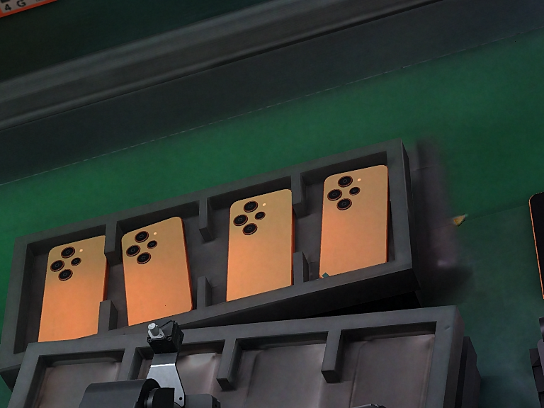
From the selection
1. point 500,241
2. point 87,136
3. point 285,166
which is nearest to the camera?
point 500,241

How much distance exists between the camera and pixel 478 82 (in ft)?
7.67

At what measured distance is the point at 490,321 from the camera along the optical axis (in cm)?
205.5

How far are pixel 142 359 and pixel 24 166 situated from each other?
573mm

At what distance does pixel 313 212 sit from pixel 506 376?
0.33 meters

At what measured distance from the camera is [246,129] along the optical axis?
242.3 centimetres

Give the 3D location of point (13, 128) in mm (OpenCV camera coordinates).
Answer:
(-351, -102, 2587)

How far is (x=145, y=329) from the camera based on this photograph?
2.12 m

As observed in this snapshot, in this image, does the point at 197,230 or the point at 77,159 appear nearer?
the point at 197,230

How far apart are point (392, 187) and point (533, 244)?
0.17 meters

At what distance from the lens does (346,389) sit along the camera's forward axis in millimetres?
1901

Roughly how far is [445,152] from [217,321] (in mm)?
369

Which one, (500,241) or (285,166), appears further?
(285,166)

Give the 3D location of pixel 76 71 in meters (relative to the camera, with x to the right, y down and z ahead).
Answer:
(-0.269, -0.183, 2.622)

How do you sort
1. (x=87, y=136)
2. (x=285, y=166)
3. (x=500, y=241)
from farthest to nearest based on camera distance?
(x=87, y=136)
(x=285, y=166)
(x=500, y=241)

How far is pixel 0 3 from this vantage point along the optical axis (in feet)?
9.09

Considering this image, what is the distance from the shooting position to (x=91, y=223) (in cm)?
227.9

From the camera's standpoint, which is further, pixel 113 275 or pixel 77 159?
pixel 77 159

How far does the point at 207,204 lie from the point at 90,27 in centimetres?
55.3

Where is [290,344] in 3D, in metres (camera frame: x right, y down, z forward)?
(0.019, 0.145, 1.964)

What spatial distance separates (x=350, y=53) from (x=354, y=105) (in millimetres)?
103

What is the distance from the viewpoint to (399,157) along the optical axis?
2.18m

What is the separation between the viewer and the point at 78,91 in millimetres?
2588
